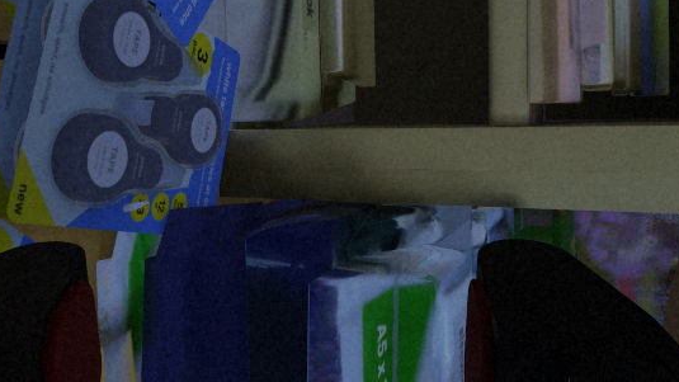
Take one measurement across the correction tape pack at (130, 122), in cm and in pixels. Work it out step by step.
Actual size ≈ 11.7 cm
Edges: (106, 229), (156, 7)
Apparent size = √((156 − 106)² + (229 − 7)²) = 228 px
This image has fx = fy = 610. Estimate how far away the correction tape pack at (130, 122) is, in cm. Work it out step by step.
Distance from the camera = focal length × actual size ÷ apparent size = 610 × 11.7 ÷ 228 = 31.3 cm
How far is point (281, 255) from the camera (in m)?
0.348
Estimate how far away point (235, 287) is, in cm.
37.4
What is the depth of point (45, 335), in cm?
13.3
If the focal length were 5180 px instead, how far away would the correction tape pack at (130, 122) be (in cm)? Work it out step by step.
Distance from the camera = focal length × actual size ÷ apparent size = 5180 × 11.7 ÷ 228 = 265.8 cm
